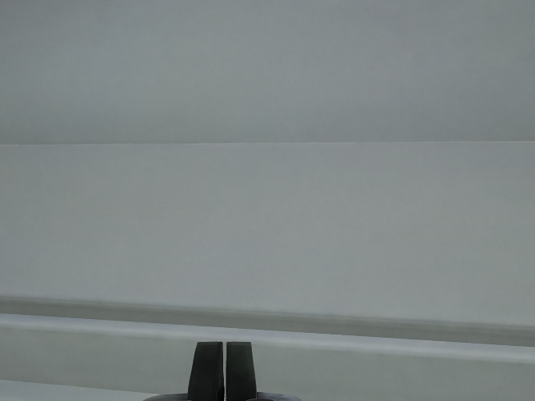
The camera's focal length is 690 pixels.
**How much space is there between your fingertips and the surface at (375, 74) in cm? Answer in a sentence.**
Measured from the fingertips, the surface at (375, 74) is 18.7cm away.

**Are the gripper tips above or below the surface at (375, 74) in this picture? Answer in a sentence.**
In the picture, the gripper tips are below the surface at (375, 74).

